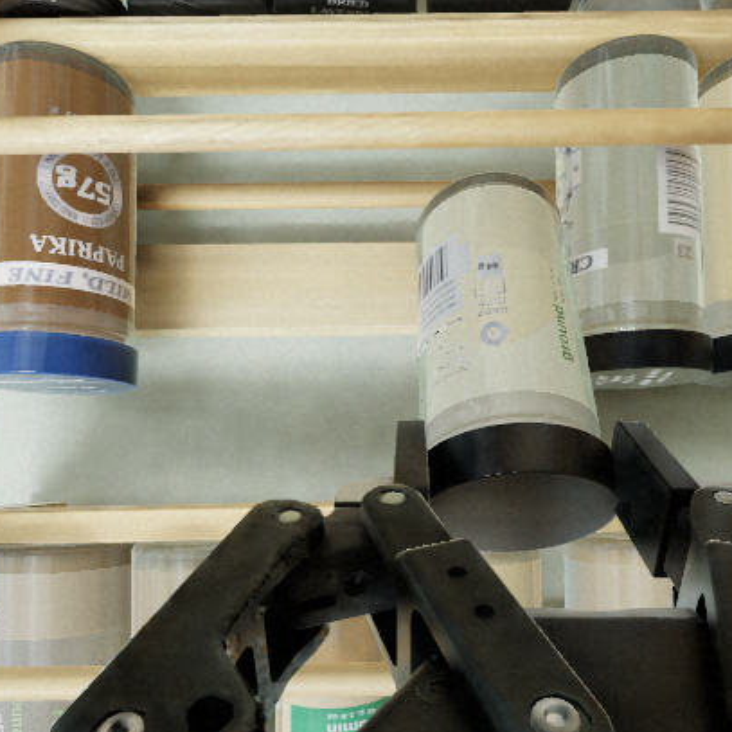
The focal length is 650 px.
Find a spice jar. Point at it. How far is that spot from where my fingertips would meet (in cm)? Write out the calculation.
Where the fingertips would meet: at (515, 450), depth ≈ 16.8 cm
Spice jar: at (472, 285), depth ≈ 17.6 cm
Forward = object depth - fingertip depth = 17.6 - 16.8 = 0.8 cm
Right of the fingertips ≈ -1.0 cm
Down from the fingertips ≈ -4.5 cm
Straight-line distance = sqrt(forward^2 + right^2 + down^2) = sqrt(0.8^2 + (-1.0)^2 + (-4.5)^2) = 4.7 cm
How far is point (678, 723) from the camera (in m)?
0.077
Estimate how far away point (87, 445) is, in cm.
27.0
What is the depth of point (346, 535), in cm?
11.8
